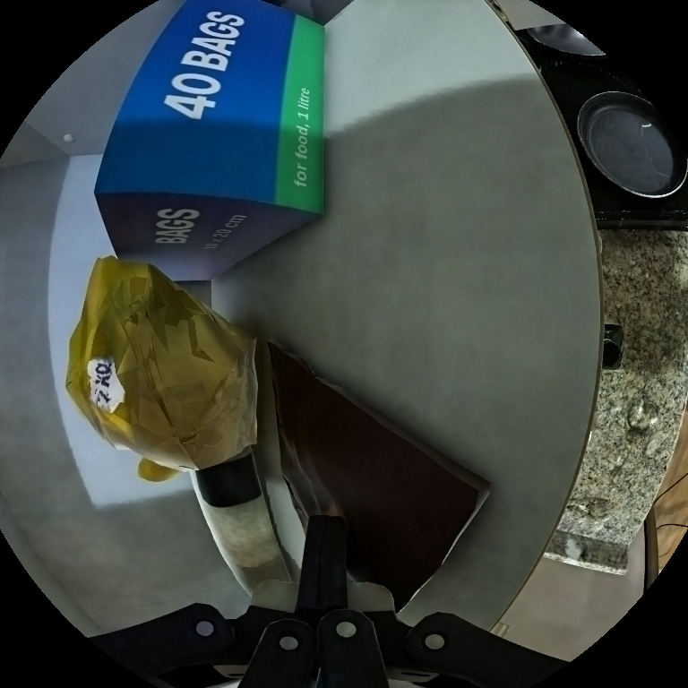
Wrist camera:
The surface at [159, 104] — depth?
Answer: 0.046 meters
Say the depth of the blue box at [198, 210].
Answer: 0.074 meters
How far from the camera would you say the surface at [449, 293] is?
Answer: 0.059 meters
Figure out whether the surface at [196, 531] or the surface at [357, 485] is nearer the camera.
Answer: The surface at [357, 485]
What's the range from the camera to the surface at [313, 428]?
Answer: 0.093 meters
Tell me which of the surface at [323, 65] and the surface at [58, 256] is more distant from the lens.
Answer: The surface at [58, 256]
